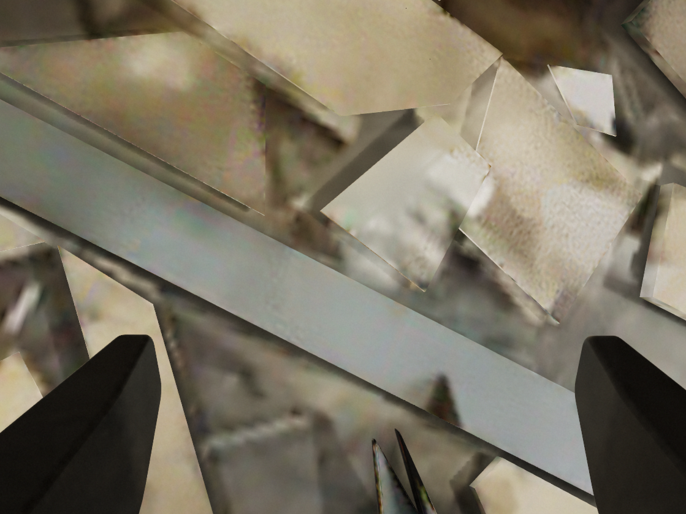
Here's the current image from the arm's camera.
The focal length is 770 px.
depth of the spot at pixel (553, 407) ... 7.8 in.
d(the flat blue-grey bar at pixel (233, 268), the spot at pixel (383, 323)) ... 1.5 in.
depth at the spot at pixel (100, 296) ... 6.4 in.
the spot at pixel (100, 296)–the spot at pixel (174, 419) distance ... 1.2 in.
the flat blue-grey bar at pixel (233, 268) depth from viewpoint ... 6.8 in.
